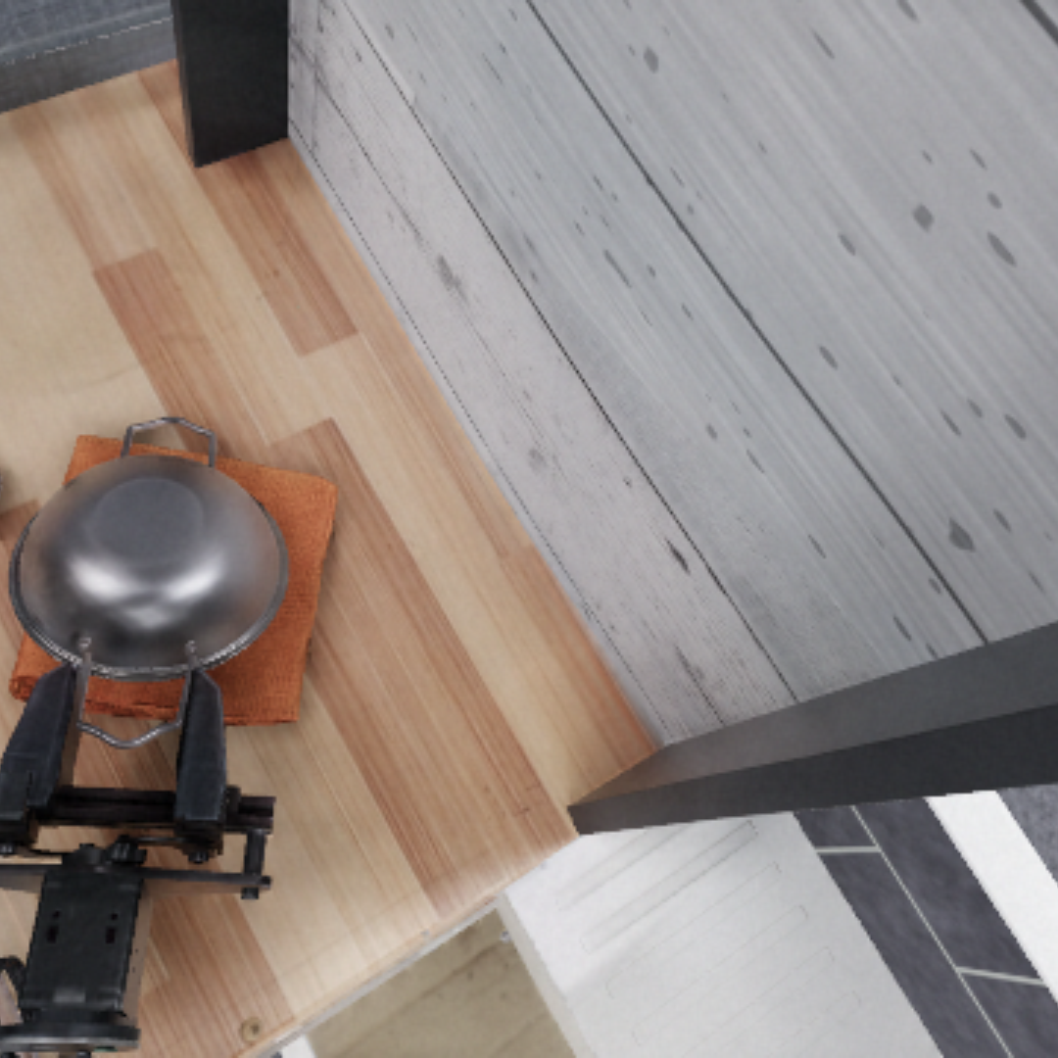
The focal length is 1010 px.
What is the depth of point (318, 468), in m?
0.430
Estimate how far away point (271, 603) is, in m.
0.376
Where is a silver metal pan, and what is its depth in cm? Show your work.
Pixel: (121, 580)
Edge pixels: (62, 488), (221, 664)
Span in pixels = √((221 − 62)² + (664 − 488)²) = 237 px
Physical span ≈ 8.5 cm
Distance = focal length × physical span / span in pixels = 1010 × 8.5 / 237 = 36.2 cm
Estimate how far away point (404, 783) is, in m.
0.396
